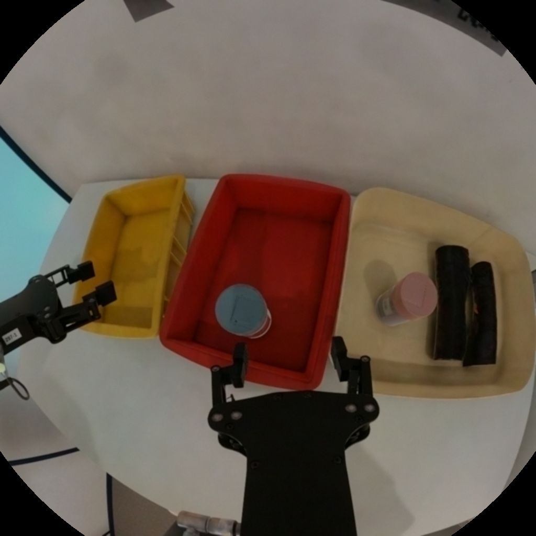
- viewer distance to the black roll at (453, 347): 8.0 inches
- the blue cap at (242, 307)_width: 2.0 inches
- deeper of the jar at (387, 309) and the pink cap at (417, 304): the jar
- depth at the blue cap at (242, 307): 8.3 inches
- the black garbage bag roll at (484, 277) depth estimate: 9.1 inches
